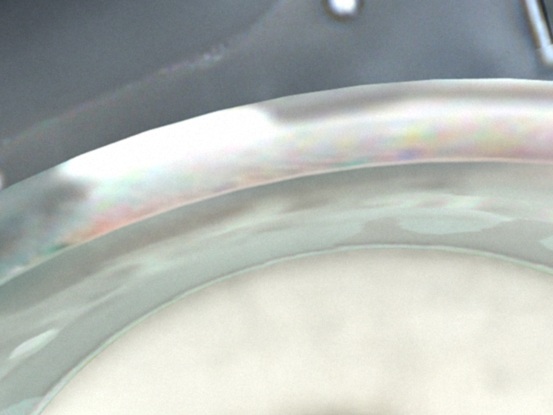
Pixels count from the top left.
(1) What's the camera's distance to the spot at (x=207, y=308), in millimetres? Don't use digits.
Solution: One hundred ninety-five millimetres
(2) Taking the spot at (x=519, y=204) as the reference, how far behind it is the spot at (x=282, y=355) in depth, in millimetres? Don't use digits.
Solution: Fifty-six millimetres
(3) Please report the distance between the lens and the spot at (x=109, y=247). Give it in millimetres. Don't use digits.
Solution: One hundred twenty-four millimetres
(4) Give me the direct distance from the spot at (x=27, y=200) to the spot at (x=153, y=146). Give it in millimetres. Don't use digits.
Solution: Nineteen millimetres
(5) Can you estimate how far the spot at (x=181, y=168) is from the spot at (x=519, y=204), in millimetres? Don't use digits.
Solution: Sixty-four millimetres
